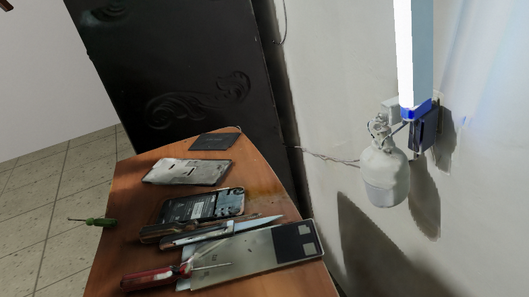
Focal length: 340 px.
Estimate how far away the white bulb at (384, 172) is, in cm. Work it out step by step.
Real size ≈ 7.2 cm
Endpoints: (362, 178), (409, 166)
Size in the image = √((409 − 362)² + (178 − 166)²) = 49 px
Depth = focal length × real size ÷ size in the image = 340 × 7.2 ÷ 49 = 50.0 cm
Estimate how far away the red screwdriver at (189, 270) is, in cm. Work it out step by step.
Real size ≈ 13.1 cm
Endpoints: (120, 284), (232, 262)
Size in the image = √((232 − 120)² + (284 − 262)²) = 114 px
Depth = focal length × real size ÷ size in the image = 340 × 13.1 ÷ 114 = 39.1 cm
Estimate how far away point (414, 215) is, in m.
0.61
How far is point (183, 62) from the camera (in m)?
0.83
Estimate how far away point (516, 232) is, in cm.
41.7
